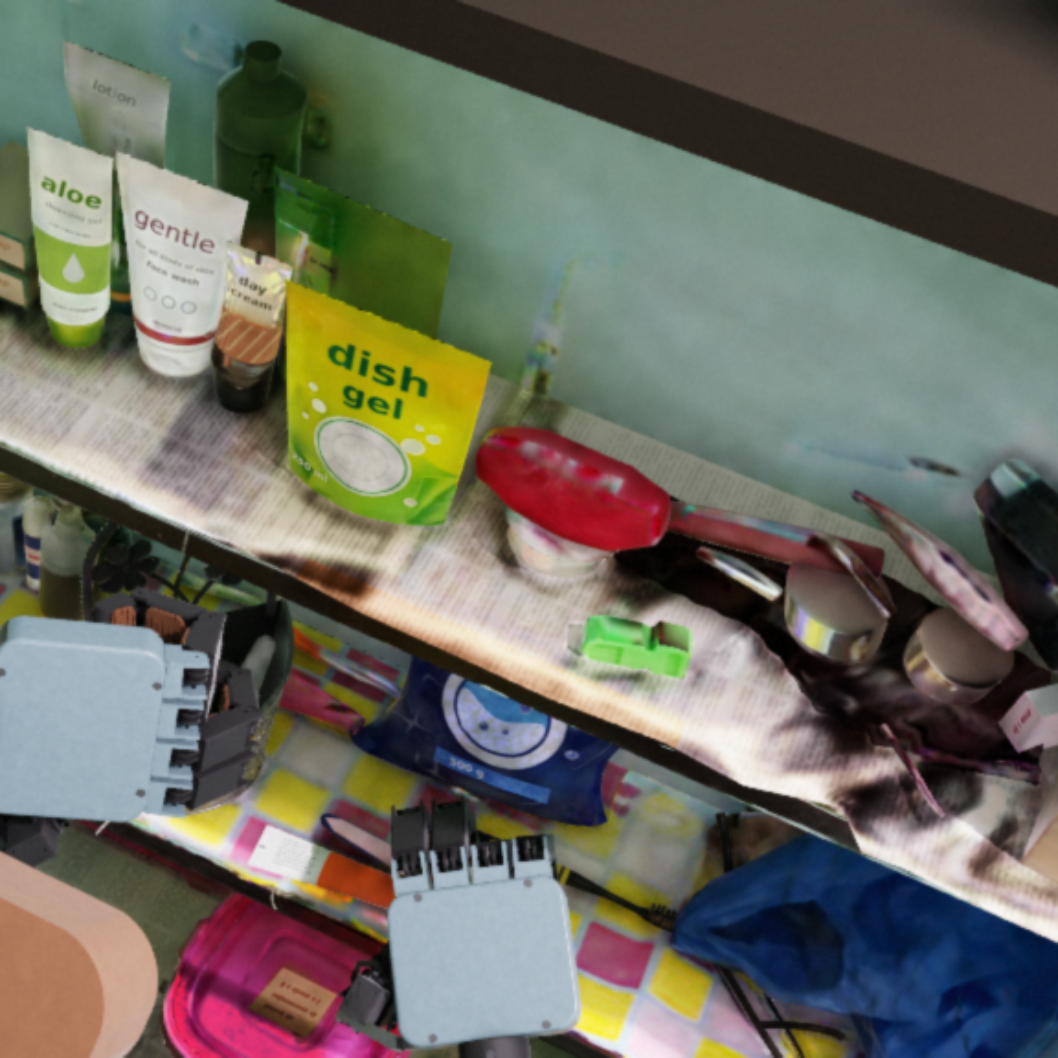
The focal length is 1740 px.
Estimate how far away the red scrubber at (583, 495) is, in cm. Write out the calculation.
Physical size ≈ 10.9 cm
Endpoints: (477, 450), (664, 530)
Apparent size = sqrt((664 - 477)^2 + (530 - 450)^2) = 203 px
Distance = focal length * physical size / apparent size = 1740 * 10.9 / 203 = 93.4 cm
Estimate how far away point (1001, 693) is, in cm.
93.1
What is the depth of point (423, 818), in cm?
109.8
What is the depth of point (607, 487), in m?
0.92
